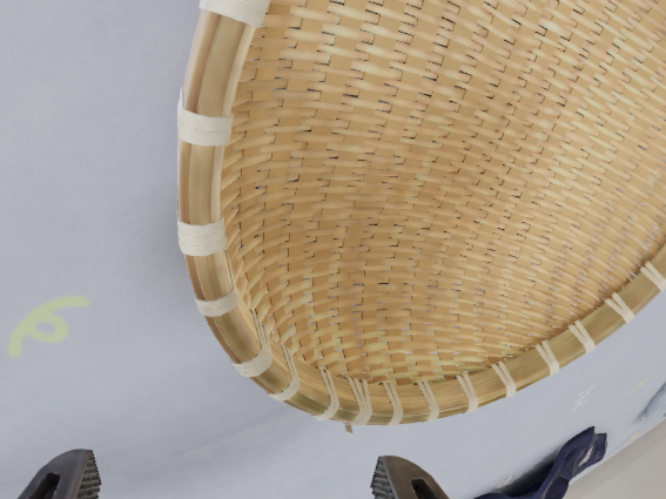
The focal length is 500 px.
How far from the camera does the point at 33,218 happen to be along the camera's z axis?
0.167 metres

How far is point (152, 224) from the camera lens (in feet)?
0.625

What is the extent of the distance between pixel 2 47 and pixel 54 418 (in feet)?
0.694

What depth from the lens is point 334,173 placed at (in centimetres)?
20.4

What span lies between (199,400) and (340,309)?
0.112 meters

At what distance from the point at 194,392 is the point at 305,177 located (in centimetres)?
14.9

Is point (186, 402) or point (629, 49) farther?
point (186, 402)

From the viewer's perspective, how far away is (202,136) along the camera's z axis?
0.302 feet

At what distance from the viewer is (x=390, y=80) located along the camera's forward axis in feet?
0.611

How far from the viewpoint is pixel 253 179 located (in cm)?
17.5

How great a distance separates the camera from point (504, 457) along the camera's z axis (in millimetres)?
606

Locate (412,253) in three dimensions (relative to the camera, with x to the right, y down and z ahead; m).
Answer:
(0.040, 0.002, 0.250)

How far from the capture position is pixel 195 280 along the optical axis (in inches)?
4.69

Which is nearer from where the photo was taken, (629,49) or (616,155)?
(629,49)

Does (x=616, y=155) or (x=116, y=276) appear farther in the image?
(x=616, y=155)

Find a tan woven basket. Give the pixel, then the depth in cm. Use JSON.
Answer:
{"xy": [223, 44], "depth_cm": 8.2}

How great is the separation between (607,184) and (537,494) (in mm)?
593

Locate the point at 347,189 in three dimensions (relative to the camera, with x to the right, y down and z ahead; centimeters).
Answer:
(0.6, -2.5, 21.3)
